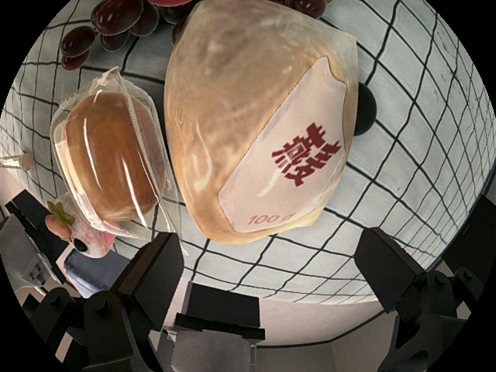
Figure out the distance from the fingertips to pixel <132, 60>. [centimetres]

Estimated at 13.1 cm.

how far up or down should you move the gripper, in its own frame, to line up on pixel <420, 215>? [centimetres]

In the gripper frame, the vertical correction needed to align with pixel <420, 215> is 2.6 cm down.

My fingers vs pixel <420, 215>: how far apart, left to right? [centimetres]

That's 19.0 cm to the right.

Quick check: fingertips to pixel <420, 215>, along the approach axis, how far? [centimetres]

Around 5.1 cm to go.

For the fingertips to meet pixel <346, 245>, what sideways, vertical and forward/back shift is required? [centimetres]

Travel 8.2 cm to the right, 4.9 cm down and 5.4 cm forward.

